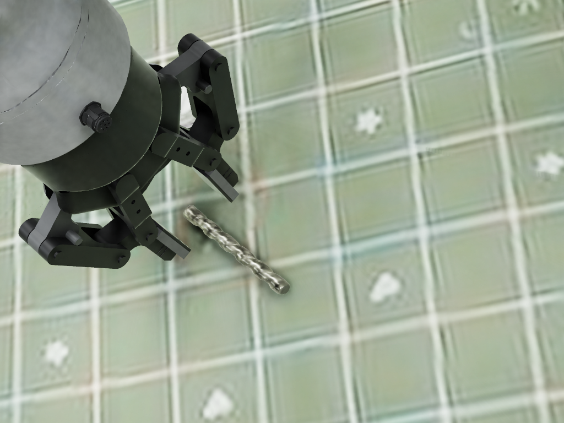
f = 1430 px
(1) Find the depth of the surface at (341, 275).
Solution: 75.6 centimetres
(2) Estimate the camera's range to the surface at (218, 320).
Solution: 77.2 centimetres
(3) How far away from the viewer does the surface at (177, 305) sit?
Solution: 78.4 centimetres
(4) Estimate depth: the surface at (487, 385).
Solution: 70.5 centimetres
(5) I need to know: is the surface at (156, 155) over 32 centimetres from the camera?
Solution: Yes
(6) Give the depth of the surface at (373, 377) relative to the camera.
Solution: 72.8 centimetres
